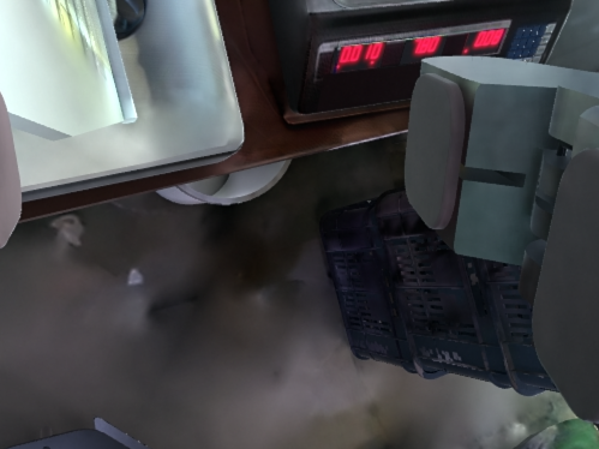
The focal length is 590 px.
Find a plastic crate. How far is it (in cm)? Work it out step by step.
Location: (461, 307)
Edges: (392, 188), (482, 380)
Apparent size = √((482 - 392)² + (380 - 188)²) = 212 px
Physical size ≈ 39.6 cm
Distance from the camera = focal length × physical size / apparent size = 590 × 39.6 / 212 = 110.2 cm
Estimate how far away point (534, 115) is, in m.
0.102
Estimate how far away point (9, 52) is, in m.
0.298
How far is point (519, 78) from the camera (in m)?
0.109
